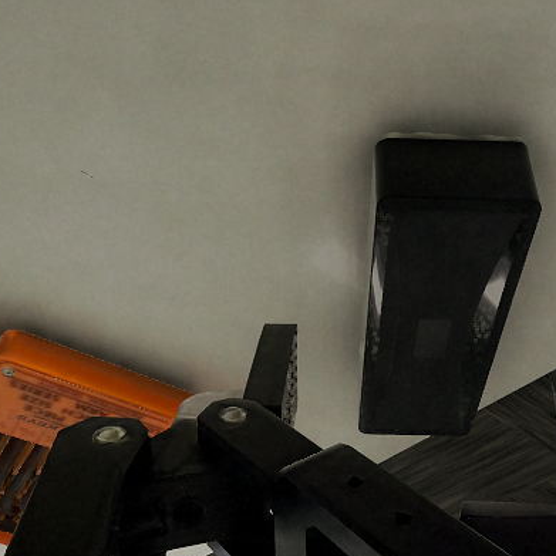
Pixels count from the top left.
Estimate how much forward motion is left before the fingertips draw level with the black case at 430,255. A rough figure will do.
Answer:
about 5 cm
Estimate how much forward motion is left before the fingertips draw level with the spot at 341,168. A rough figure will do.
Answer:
about 7 cm
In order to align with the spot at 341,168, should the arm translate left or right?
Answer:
left
